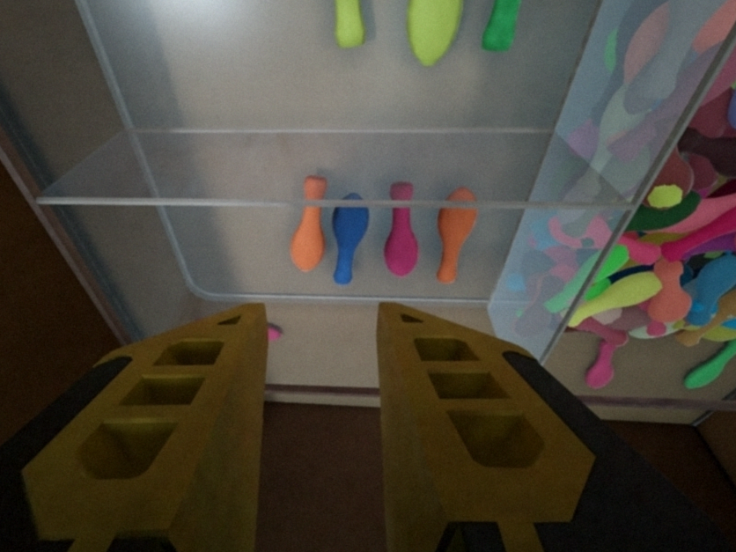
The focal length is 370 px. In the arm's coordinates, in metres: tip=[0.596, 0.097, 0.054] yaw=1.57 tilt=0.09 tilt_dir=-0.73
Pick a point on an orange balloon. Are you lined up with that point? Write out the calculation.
Orange balloon: pixel (310, 253)
Spot straight below the gripper: (334, 195)
Gap right in the image: about -0.010 m
Gap up in the image: about -0.026 m
Image right, in the arm's axes = (cos(yaw), sin(yaw)) = (cos(1.57), sin(1.57)) = (0.001, 1.000)
Image up, in the arm's axes = (-sin(yaw), cos(yaw)) = (-1.000, 0.001)
Move = gap right * image right + gap up * image up = -0.010 * (0.001, 1.000) + (-0.026) * (-1.000, 0.001) = (0.026, -0.010) m
Target = tip + move = (0.596, 0.097) + (0.026, -0.010) = (0.622, 0.087) m
Distance to move = sqrt(0.026^2 + (-0.010)^2) = 0.028 m
Lined up (within 0.02 m)? 0.028 >= 0.02, so no
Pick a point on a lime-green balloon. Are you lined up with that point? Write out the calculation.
Lime-green balloon: pixel (427, 3)
Spot straight below the gripper: (334, 195)
Gap right in the image: about 0.025 m
Gap up in the image: about 0.065 m
Image right, in the arm's axes = (cos(yaw), sin(yaw)) = (cos(1.57), sin(1.57)) = (0.001, 1.000)
Image up, in the arm's axes = (-sin(yaw), cos(yaw)) = (-1.000, 0.001)
Move = gap right * image right + gap up * image up = 0.025 * (0.001, 1.000) + 0.065 * (-1.000, 0.001) = (-0.065, 0.025) m
Target = tip + move = (0.596, 0.097) + (-0.065, 0.025) = (0.531, 0.122) m
Distance to move = sqrt((-0.065)^2 + 0.025^2) = 0.070 m
Lined up (within 0.02 m)? 0.070 >= 0.02, so no
